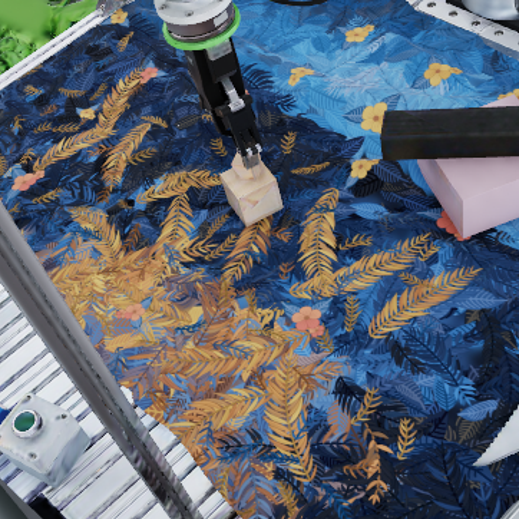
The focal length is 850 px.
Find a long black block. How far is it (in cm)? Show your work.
Position in the image: (512, 129)
Edges: (494, 106), (496, 157)
Size in the image = sqrt((496 - 494)^2 + (157 - 106)^2) = 51 px
Physical size: about 6.4 cm
Distance from the camera = focal length * physical size / size in the image = 850 * 6.4 / 51 = 106.7 cm
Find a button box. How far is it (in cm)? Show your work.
Position in the image: (42, 453)
Edges: (9, 414), (75, 463)
Size in the image = sqrt((75 - 9)^2 + (463 - 414)^2) = 82 px
Physical size: about 9.8 cm
Distance from the camera = focal length * physical size / size in the image = 850 * 9.8 / 82 = 101.6 cm
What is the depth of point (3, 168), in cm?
137.2
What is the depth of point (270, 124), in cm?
131.6
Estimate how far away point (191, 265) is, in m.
1.174
